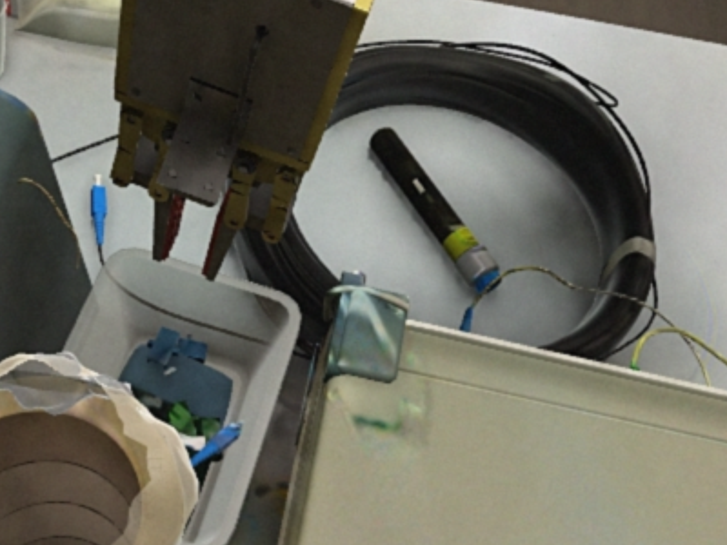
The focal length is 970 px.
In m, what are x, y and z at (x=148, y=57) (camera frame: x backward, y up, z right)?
(-0.400, 0.088, -0.088)

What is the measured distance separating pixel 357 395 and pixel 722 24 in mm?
1989

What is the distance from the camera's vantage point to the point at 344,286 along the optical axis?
1.481 feet

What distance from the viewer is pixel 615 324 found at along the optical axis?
0.663 meters

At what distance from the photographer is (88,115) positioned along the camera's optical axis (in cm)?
73.5

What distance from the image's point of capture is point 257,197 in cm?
48.5

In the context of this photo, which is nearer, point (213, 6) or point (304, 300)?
point (213, 6)

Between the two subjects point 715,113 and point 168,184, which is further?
point 715,113

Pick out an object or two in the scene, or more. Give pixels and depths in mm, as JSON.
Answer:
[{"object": "black cable coil", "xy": [567, 146], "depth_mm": 779}, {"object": "beige electronic test instrument", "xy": [584, 544], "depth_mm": 423}]

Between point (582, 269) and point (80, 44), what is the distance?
429 mm

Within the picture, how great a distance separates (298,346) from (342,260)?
9.1 cm

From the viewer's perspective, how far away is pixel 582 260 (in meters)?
0.753

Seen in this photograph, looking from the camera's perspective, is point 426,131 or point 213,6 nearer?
point 213,6

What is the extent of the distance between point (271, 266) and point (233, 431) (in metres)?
0.124

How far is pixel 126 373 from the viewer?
0.599 m

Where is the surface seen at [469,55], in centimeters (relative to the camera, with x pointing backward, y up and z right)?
(-78.4, 16.9, 8.2)

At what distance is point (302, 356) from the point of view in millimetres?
630

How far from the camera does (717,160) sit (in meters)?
0.846
